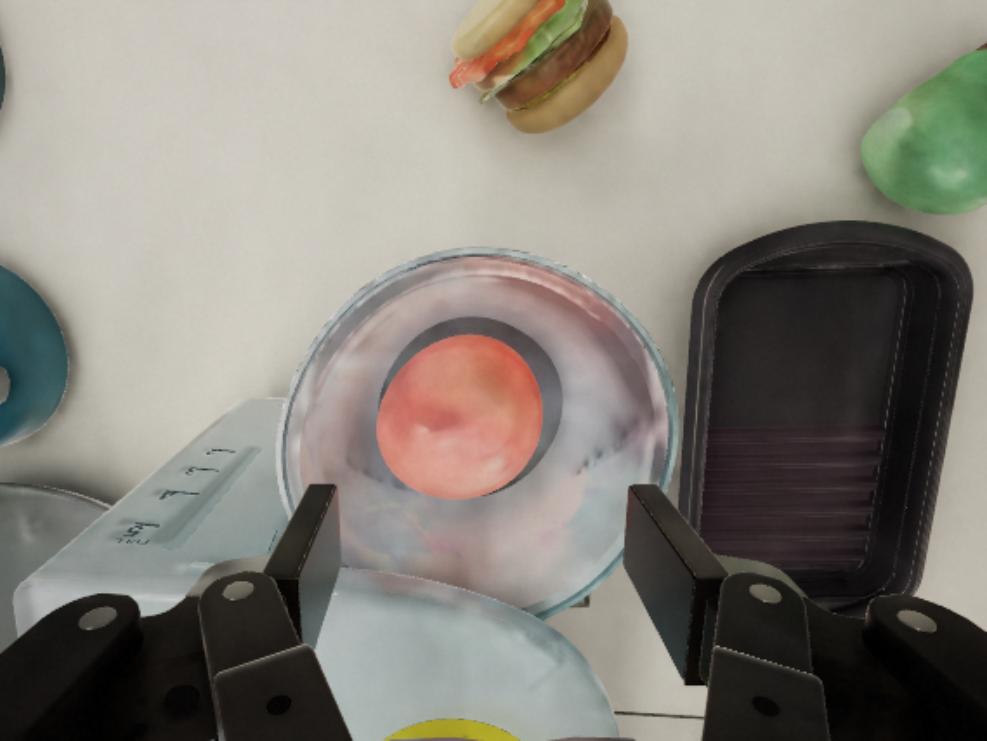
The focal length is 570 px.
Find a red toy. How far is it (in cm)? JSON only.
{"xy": [465, 427], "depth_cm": 16.4}
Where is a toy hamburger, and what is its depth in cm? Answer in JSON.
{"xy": [552, 77], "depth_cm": 25.8}
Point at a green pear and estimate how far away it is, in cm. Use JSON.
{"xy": [944, 125], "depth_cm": 26.6}
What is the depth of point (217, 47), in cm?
31.7
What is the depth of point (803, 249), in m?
0.308
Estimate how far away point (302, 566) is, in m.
0.098
